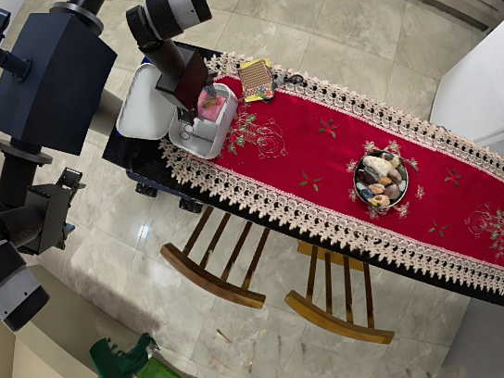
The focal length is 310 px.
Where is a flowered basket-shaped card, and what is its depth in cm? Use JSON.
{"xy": [258, 73], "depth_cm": 79.0}
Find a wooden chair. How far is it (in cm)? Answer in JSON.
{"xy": [170, 252], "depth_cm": 91.3}
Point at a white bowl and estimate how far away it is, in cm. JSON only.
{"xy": [359, 166], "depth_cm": 73.6}
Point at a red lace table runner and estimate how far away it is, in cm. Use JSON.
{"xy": [499, 231], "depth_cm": 67.7}
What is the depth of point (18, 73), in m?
0.517
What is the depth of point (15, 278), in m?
0.206
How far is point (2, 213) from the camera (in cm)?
25.9
